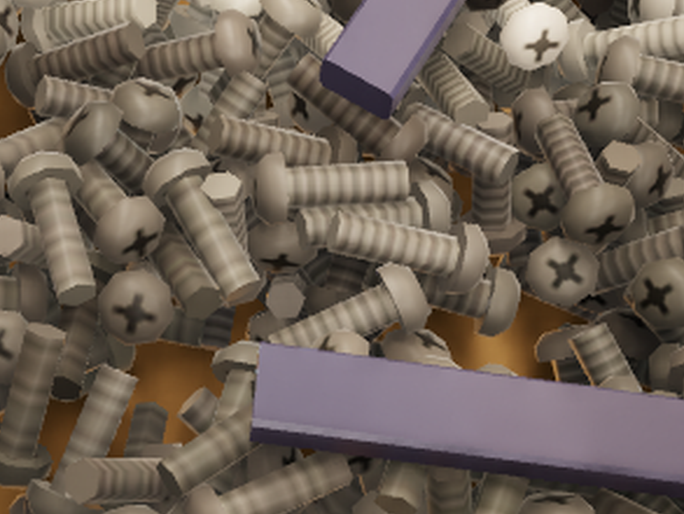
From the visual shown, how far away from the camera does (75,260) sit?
13.6cm

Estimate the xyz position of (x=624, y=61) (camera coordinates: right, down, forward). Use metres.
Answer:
(0.033, -0.023, 0.165)

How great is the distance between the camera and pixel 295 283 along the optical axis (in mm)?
153

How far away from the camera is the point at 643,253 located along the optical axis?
0.161 m

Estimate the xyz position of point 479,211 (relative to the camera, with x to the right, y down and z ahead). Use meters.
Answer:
(0.016, -0.005, 0.164)

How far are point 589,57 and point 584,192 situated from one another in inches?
1.07

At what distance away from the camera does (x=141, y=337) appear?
13.8cm

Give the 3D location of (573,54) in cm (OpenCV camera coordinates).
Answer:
(2.9, -2.5, 17.2)

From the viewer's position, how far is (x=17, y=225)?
0.135 meters

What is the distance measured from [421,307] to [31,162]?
0.149 ft

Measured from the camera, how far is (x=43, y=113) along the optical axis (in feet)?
0.491

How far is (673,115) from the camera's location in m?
0.174

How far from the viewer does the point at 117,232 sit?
13.9 cm

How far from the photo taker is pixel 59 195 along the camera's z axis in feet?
0.460
